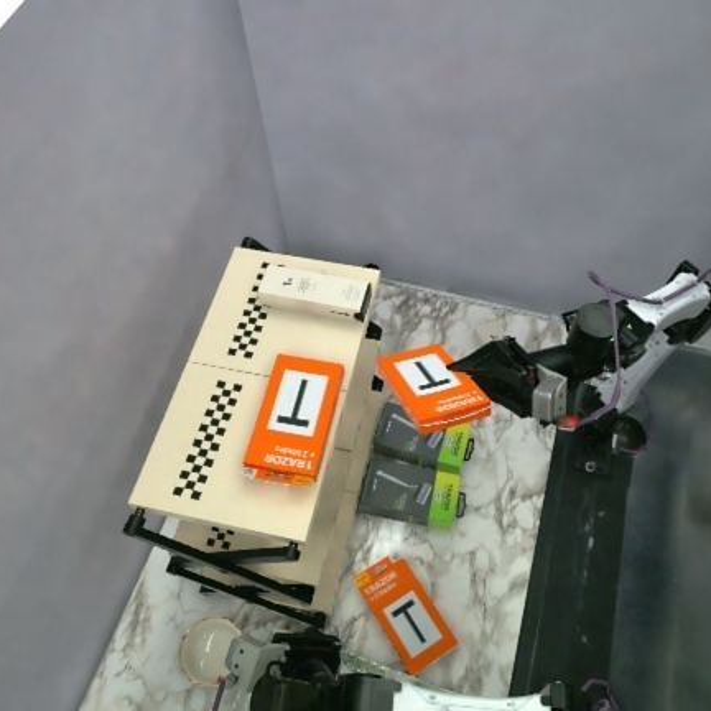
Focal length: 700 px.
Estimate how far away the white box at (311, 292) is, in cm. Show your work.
True span ≈ 17.3 cm
Endpoints: (260, 283), (368, 303)
Span in the image = √((368 − 260)² + (303 − 283)²) = 110 px
Depth = focal length × true span ÷ span in the image = 700 × 17.3 ÷ 110 = 110.1 cm
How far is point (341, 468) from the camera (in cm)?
118.9
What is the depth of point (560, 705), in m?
0.796
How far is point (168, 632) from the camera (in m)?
1.277
